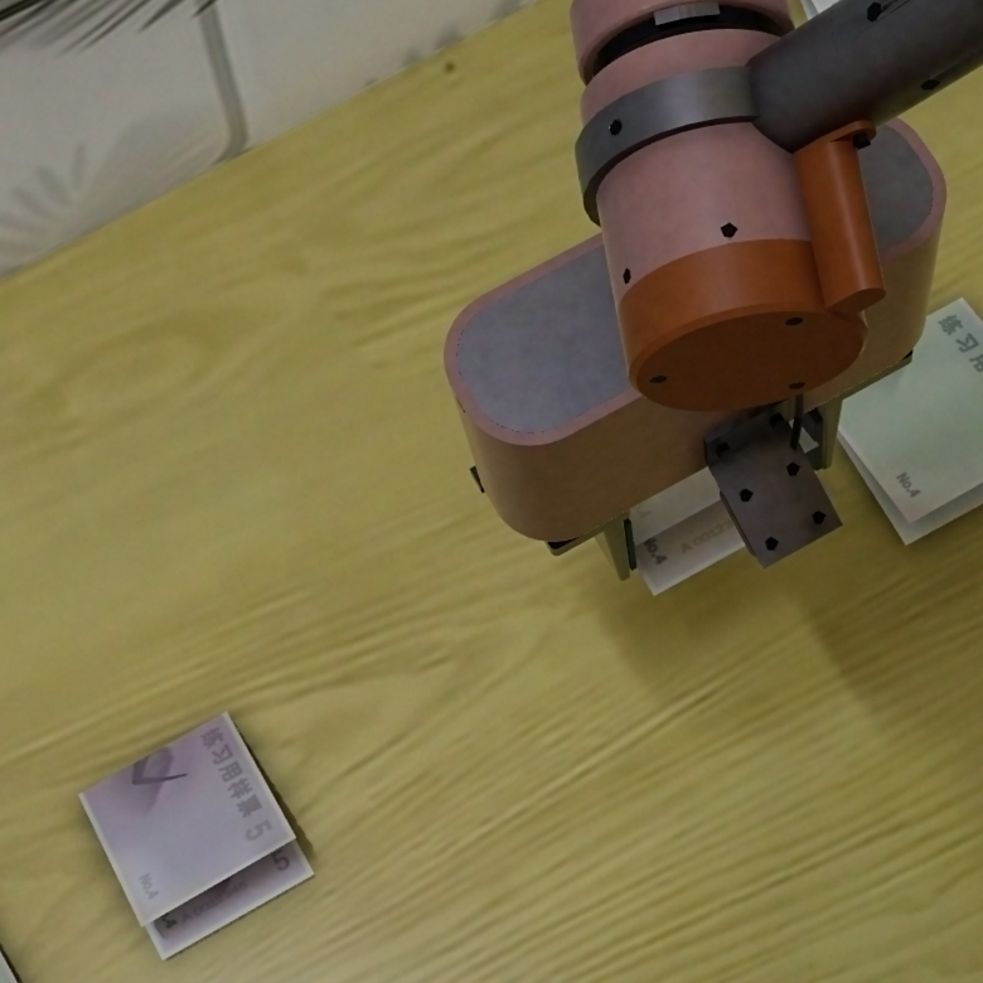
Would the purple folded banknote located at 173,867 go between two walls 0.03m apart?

No.

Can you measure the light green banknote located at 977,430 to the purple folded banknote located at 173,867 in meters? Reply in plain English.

Just about 0.317m.

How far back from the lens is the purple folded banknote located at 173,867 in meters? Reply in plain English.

It's about 0.976m away.

